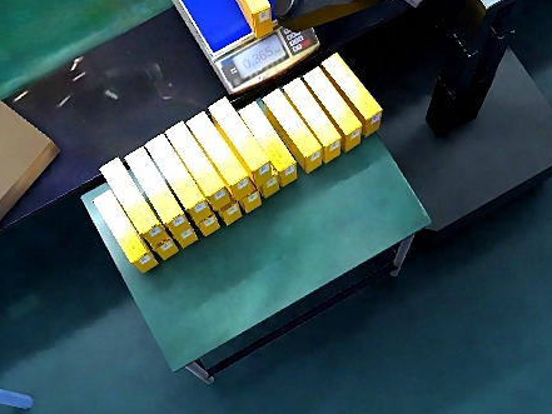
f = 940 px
**Question:** What is the range offset of pixel (463, 129) behind pixel (55, 108) (cm)? Tell me briefly.
**Answer:** The depth gap between pixel (55, 108) and the farther pixel (463, 129) is 48 cm.

**Question:** I'm wondering how far pixel (418, 353) is from pixel (463, 129). Report lengths in cm. Tell me briefly.
**Answer:** The distance from pixel (463, 129) to pixel (418, 353) is 76 cm.

**Question:** Guess how far pixel (418, 353) is from the lens. Report lengths in cm. Tell me briefly.
**Answer:** Along the camera's viewing axis, pixel (418, 353) is 314 cm out.

